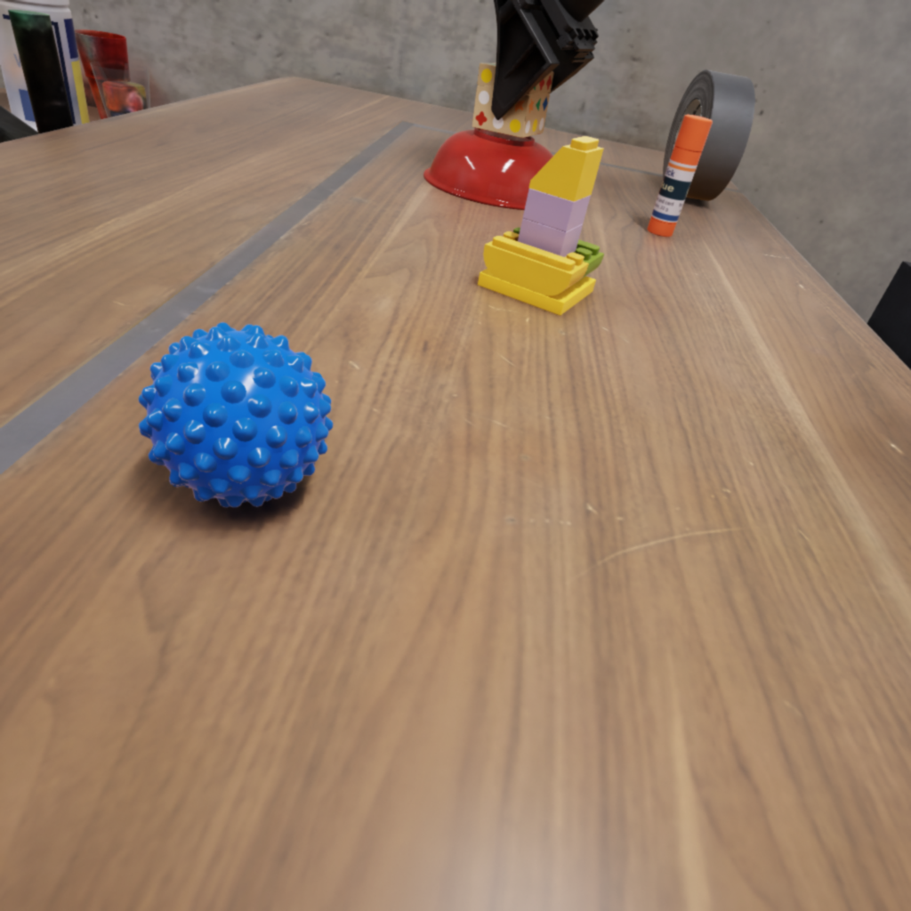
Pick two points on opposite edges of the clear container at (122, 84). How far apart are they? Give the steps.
Real size ≈ 8.0 cm
Endpoints: (98, 90), (149, 78)
Apparent size = √((149 − 98)² + (90 − 78)²) = 52 px
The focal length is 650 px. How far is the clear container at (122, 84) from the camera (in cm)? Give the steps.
Distance from the camera = focal length × real size ÷ apparent size = 650 × 8.0 ÷ 52 = 100.0 cm
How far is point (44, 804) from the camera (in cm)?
14.9
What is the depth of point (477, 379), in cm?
34.6
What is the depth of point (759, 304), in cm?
52.4
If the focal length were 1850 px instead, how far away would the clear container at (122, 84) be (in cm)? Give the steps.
Distance from the camera = focal length × real size ÷ apparent size = 1850 × 8.0 ÷ 52 = 284.6 cm
